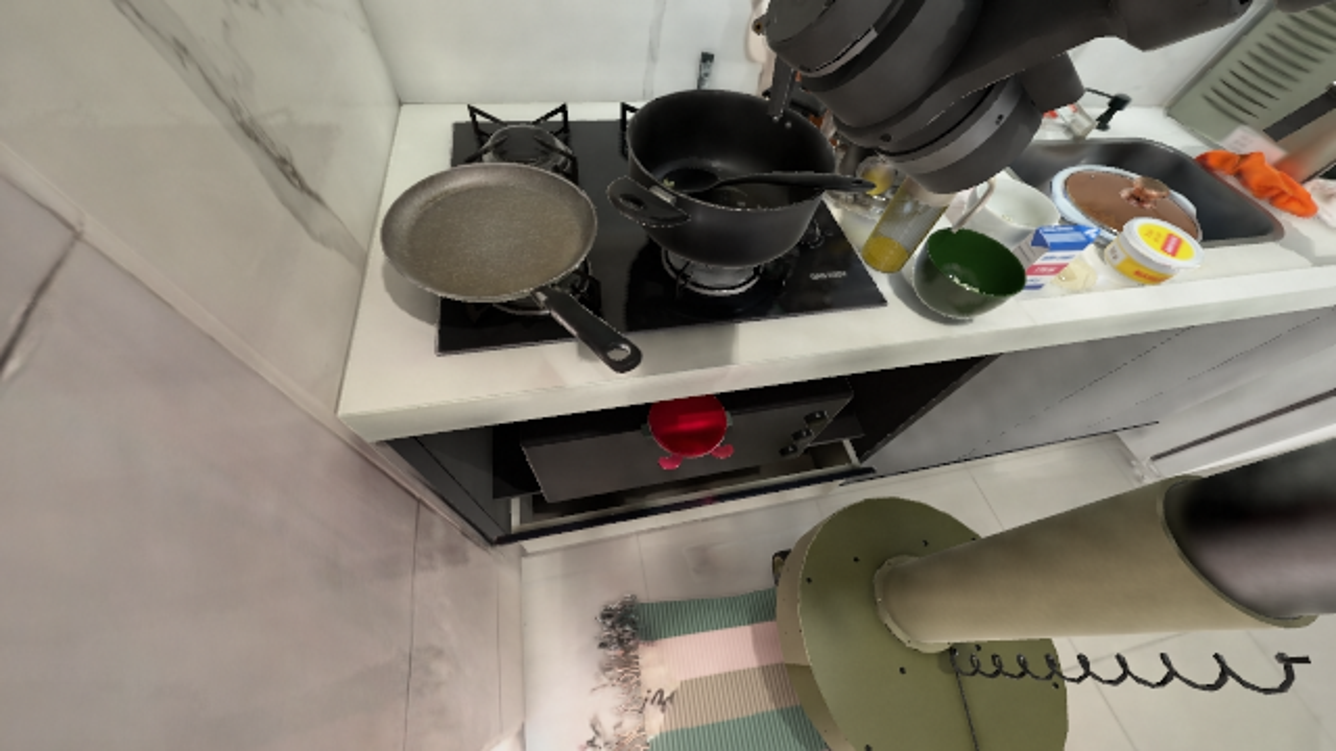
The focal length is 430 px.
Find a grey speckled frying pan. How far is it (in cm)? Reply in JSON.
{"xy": [497, 259], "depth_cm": 48.4}
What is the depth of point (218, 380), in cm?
29.2
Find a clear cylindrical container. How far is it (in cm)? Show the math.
Position in the image: (898, 222)
Opposite edges: (877, 271), (920, 202)
Apparent size = sqrt((920 - 877)^2 + (271 - 202)^2) = 81 px
True size: about 10.4 cm
Distance from the camera = focal length * true size / apparent size = 430 * 10.4 / 81 = 55.2 cm
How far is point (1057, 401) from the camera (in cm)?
95.7
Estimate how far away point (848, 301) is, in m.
0.574
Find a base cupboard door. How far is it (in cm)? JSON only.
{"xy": [1009, 382], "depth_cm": 78.4}
